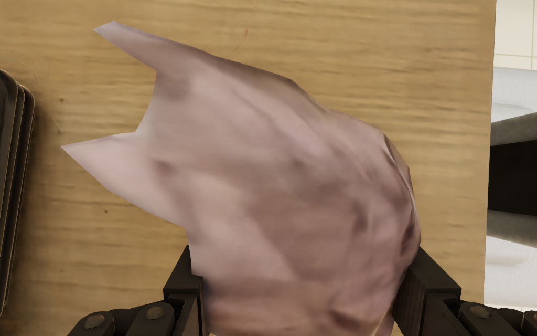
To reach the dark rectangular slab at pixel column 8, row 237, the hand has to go left.
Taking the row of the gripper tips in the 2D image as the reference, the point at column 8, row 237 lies above it.
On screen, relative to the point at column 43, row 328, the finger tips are higher.
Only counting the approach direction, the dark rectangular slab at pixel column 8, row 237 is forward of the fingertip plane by 4 cm.
